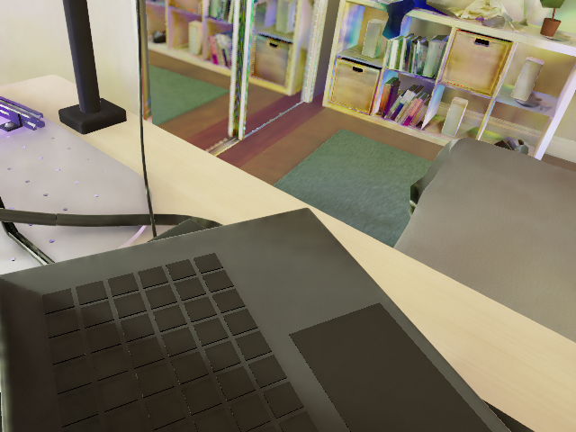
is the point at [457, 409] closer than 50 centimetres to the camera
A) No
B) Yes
B) Yes
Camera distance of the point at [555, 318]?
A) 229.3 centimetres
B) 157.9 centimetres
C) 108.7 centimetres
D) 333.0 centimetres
C) 108.7 centimetres
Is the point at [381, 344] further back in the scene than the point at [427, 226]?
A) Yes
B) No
B) No
